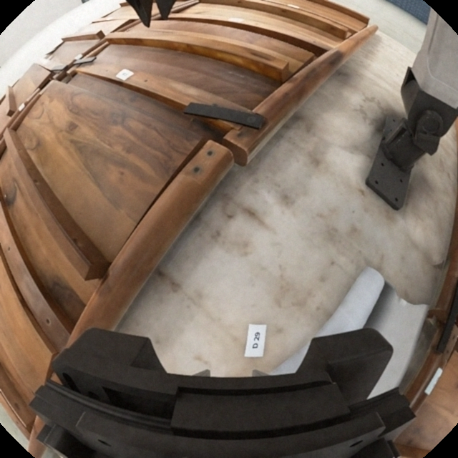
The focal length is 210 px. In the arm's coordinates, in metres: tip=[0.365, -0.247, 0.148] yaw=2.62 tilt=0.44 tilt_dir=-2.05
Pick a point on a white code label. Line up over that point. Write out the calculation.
White code label: at (257, 335)
Spot straight below the gripper: (232, 346)
Error right in the picture ≈ 0.027 m
Error up in the picture ≈ 0.012 m
Picture right, in the arm's axes = (cos(yaw), sin(yaw)) = (cos(2.62), sin(2.62)) = (-0.867, 0.498)
Picture up, in the arm's axes = (-sin(yaw), cos(yaw)) = (-0.498, -0.867)
Move = error right × picture right + error up × picture up = 0.027 × (-0.867, 0.498) + 0.012 × (-0.498, -0.867) = (-0.029, 0.003) m
New position = tip + move = (0.365, -0.247) + (-0.029, 0.003) = (0.336, -0.244) m
Distance to move = √((-0.029)² + 0.003²) = 0.029 m
Lined up to begin with (within 0.02 m)? 0.029 ≥ 0.02, so no
